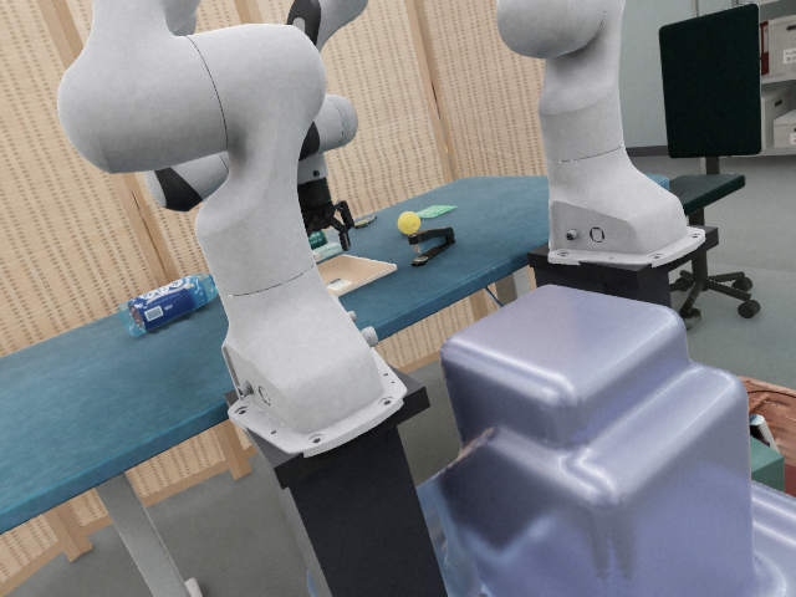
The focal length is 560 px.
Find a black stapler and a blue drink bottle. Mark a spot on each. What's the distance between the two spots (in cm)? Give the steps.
Black stapler: at (432, 238), depth ≈ 104.7 cm
Blue drink bottle: at (142, 311), depth ≈ 105.3 cm
Difference in the image plane ≈ 56.3 cm
Depth difference = 105.3 - 104.7 = 0.6 cm
Straight-line distance = √(difference in the image plane² + depth difference²) = √(56.3² + 0.6²) = 56.3 cm
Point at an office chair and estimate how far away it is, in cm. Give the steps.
Position in the image: (726, 77)
Edges: (708, 13), (721, 198)
Size in the image = √((721 - 708)² + (198 - 13)²) = 185 px
Real size ≈ 58.7 cm
Depth = focal length × real size / size in the image = 560 × 58.7 / 185 = 177.7 cm
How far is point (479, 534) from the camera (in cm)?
70.8
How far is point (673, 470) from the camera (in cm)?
52.1
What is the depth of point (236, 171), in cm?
57.3
